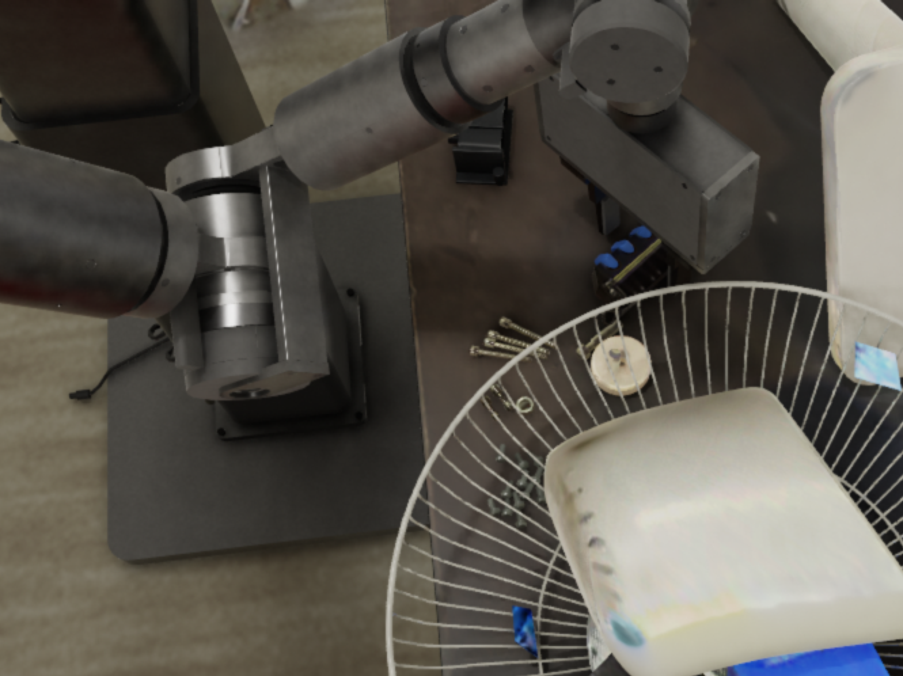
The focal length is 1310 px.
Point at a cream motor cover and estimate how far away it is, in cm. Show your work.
Position in the image: (723, 500)
Endpoints: (570, 567), (858, 506)
Apparent span = √((858 − 570)² + (567 − 506)²) = 294 px
Physical span ≈ 17.4 cm
Distance = focal length × physical span ÷ apparent span = 1310 × 17.4 ÷ 294 = 77.5 cm
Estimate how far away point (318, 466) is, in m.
1.697
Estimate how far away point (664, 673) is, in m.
0.769
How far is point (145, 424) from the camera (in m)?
1.719
